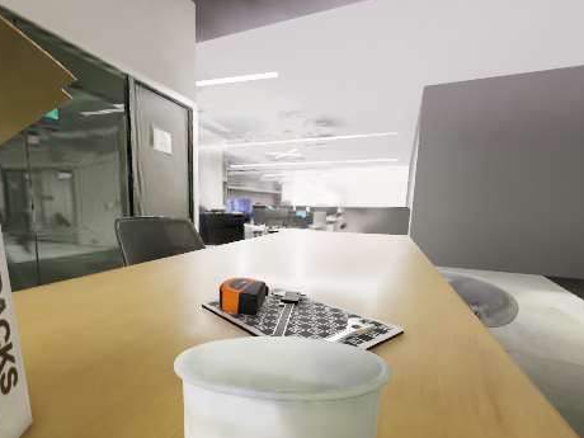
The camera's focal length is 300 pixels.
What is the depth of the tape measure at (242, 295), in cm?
56.1
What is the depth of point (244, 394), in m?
0.095
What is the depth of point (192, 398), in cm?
10.9
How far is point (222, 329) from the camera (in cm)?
48.2
